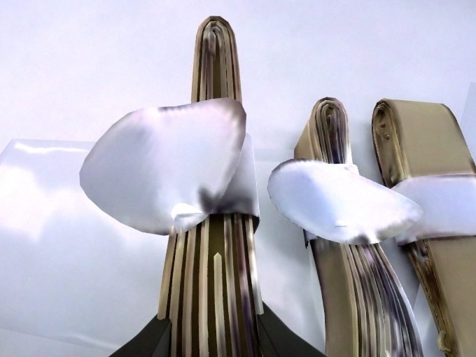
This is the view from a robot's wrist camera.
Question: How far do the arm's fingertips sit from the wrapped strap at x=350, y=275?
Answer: Approximately 81 millimeters.

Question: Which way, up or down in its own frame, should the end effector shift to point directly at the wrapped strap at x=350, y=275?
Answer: Down.

